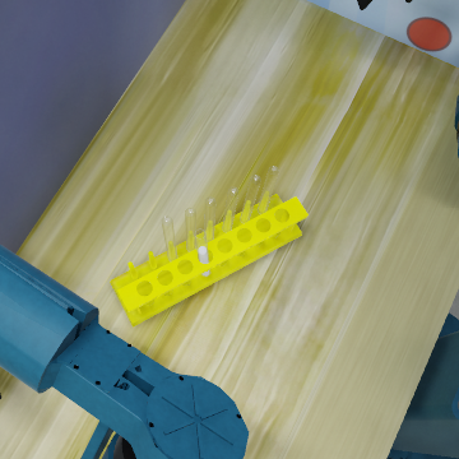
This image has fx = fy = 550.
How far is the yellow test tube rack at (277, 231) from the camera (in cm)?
78.0
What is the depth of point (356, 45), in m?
1.001
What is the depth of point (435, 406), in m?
0.740
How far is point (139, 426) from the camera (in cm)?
34.5
